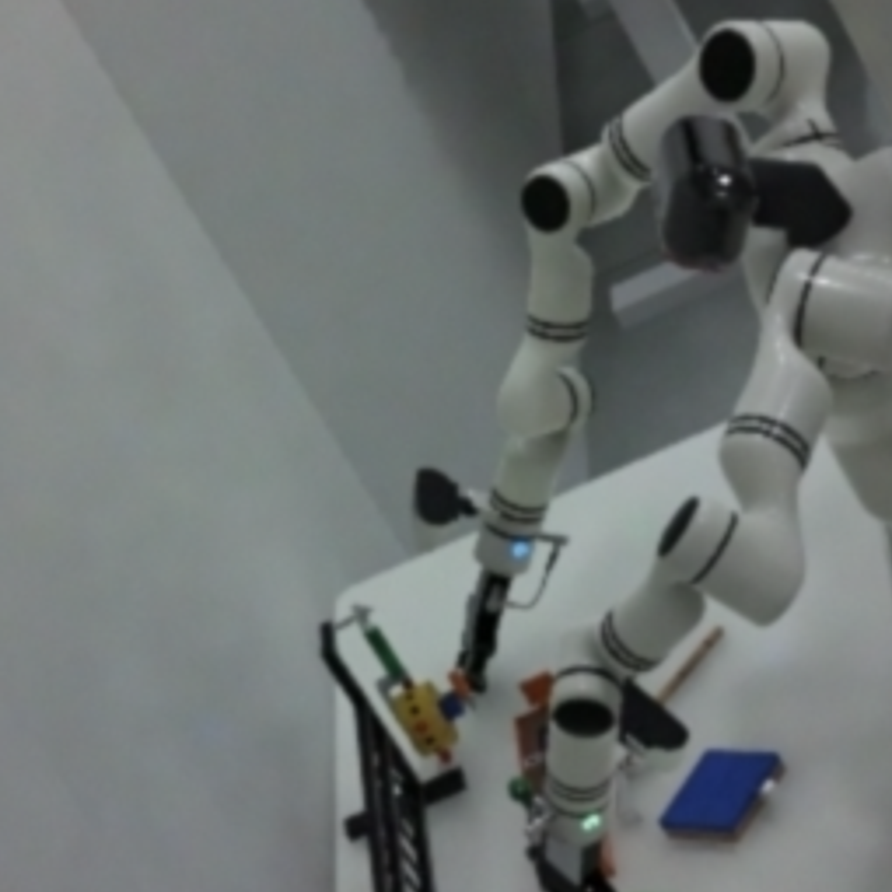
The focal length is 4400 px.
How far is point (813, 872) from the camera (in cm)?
393.1
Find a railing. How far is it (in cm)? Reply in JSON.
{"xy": [372, 816], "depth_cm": 409.6}
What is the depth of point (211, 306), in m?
4.747
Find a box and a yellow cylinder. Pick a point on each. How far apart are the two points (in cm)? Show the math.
Box: pixel (715, 792), depth ≈ 406.0 cm
Yellow cylinder: pixel (407, 704), depth ≈ 430.9 cm
Gap in the image plane ≈ 27.8 cm
Depth gap = 430.9 - 406.0 = 24.9 cm
Total distance = √(gap in the image plane² + depth gap²) = √(27.8² + 24.9²) = 37.3 cm
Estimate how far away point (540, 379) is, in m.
4.199
